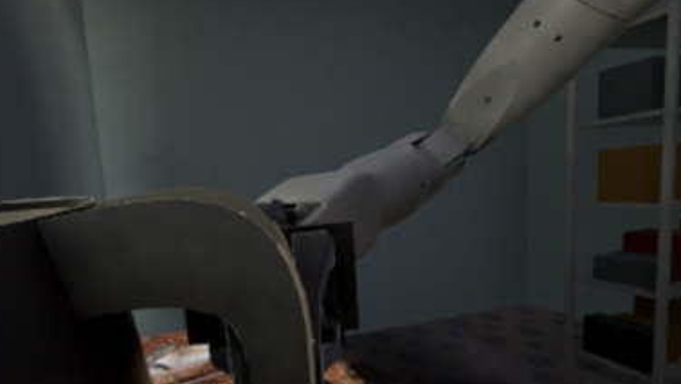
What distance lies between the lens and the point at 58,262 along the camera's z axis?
83 millimetres

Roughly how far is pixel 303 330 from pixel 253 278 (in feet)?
0.07

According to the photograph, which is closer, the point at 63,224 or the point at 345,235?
the point at 63,224

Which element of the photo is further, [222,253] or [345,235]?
[345,235]

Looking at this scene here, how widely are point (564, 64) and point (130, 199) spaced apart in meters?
0.56

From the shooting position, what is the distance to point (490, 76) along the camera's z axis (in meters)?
0.58

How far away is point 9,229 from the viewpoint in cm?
7.4

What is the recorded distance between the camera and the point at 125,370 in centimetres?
10.4

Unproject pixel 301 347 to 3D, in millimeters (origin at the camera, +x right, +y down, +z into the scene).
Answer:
(-13, 47, 105)

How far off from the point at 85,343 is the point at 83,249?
0.03 metres

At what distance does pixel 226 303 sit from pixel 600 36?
1.838 ft

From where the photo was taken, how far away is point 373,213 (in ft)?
1.36

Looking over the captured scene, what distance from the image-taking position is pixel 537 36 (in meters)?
0.53

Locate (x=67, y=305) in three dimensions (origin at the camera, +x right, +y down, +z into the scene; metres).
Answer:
(-0.078, 0.032, 0.085)

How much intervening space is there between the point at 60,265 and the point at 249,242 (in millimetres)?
53

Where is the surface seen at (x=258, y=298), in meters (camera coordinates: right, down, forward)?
(-0.026, 0.032, 0.101)

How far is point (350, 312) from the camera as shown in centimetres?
21.4

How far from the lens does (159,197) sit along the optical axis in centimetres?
12.0

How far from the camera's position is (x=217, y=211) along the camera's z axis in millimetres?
94

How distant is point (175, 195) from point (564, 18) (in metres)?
0.53
